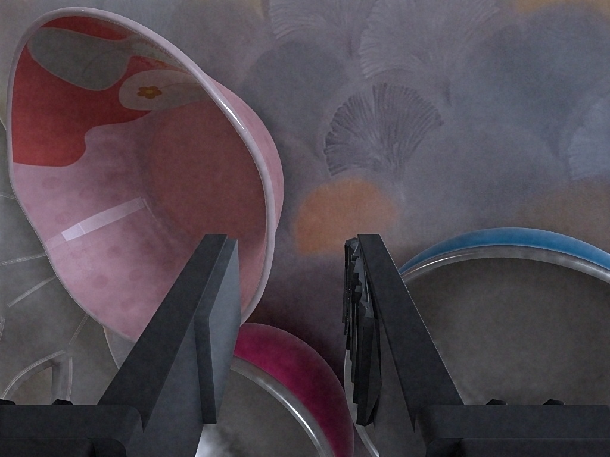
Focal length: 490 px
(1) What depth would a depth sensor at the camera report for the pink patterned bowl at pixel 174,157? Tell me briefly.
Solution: Roughly 27.1cm from the viewpoint.
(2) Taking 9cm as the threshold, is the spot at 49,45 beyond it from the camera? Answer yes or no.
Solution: Yes
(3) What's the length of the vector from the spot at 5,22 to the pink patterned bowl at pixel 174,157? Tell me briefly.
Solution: 13.6cm or so.
